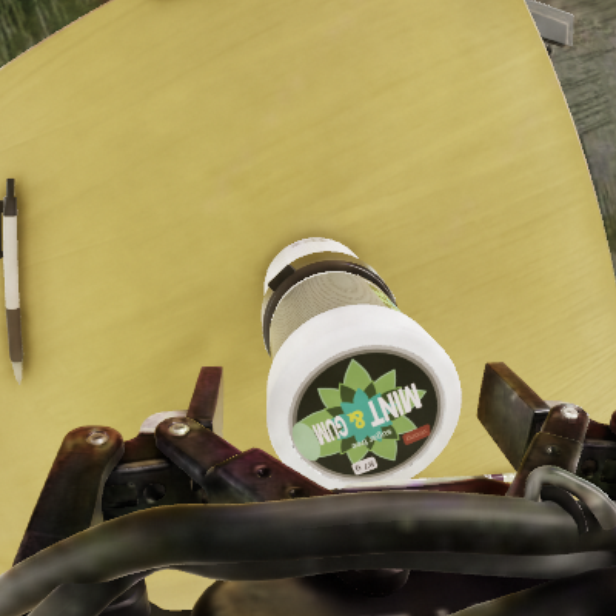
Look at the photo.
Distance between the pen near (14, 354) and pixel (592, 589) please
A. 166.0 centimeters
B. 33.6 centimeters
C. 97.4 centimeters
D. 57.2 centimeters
B
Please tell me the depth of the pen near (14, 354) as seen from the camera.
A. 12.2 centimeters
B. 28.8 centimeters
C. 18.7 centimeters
B
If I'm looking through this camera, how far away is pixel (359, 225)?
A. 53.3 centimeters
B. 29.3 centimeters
B
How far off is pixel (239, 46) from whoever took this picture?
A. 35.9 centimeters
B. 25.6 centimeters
B
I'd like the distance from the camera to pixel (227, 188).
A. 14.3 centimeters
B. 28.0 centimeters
B
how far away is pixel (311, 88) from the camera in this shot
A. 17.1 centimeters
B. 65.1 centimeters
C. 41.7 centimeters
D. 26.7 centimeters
D
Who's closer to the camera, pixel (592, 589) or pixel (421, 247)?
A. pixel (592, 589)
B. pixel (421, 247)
A
